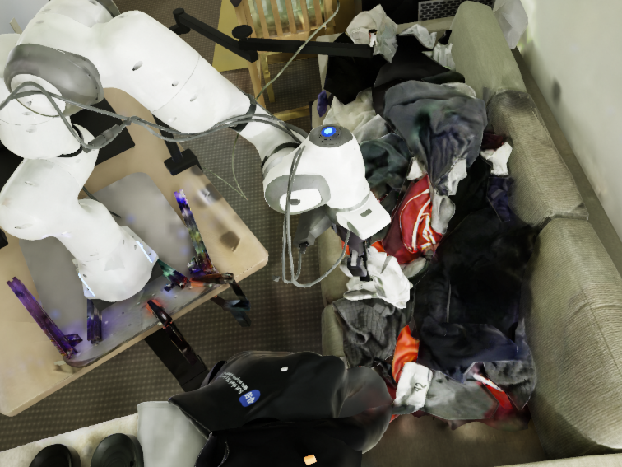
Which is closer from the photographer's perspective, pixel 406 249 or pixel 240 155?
pixel 406 249

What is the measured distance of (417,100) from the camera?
1.640 metres

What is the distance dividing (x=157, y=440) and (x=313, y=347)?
4.058 ft

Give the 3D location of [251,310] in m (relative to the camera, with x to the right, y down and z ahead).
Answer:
(-0.258, 0.330, 2.206)

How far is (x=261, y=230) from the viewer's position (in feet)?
8.136

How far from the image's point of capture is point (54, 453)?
0.854 metres

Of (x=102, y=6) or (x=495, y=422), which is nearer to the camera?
(x=102, y=6)

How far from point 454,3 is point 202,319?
1.725 meters

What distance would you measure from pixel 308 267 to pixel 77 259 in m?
1.314

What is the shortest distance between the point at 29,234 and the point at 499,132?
1.346 metres

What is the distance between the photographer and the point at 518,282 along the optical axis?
55.75 inches

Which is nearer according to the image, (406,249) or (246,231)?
(246,231)

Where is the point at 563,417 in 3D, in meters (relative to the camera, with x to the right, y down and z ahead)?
(0.596, 0.433, 1.207)

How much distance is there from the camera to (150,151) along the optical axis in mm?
1586

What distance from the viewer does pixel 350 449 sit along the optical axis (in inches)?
33.00

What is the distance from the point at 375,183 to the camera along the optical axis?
5.569 ft

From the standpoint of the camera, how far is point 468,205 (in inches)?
61.75

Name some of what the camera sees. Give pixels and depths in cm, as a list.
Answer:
- white cloth (415, 386): 133.8 cm
- red clothing (409, 235): 155.1 cm
- dark clothing (435, 133): 156.0 cm
- orange cloth (408, 354): 137.7 cm
